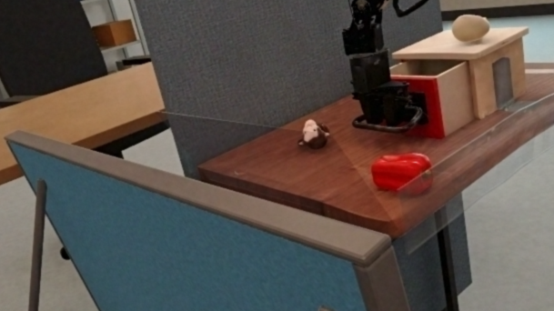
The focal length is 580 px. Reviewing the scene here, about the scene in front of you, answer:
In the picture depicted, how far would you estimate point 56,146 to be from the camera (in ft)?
2.880

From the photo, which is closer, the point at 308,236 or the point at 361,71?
the point at 308,236

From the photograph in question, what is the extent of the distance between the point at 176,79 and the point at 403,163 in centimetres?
39.1

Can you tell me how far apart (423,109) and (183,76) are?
35.8 centimetres

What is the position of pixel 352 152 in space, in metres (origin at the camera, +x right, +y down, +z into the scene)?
(0.107, -0.005, 0.818)

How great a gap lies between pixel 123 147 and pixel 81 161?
146.6cm

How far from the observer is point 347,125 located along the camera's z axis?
0.936m

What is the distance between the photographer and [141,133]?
2264 mm

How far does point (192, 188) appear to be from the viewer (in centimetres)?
58.8

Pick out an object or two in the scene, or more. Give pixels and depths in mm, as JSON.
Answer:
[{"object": "wooden drawer box", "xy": [485, 93], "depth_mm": 828}]

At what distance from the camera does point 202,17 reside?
0.886 metres

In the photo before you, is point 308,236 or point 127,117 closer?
point 308,236

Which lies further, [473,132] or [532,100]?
[532,100]

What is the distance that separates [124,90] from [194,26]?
818 millimetres

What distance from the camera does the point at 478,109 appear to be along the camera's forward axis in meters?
0.822

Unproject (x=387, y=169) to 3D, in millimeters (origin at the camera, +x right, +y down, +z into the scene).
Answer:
(126, 16, 657)

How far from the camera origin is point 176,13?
0.857 metres

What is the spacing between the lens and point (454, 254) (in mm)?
1429
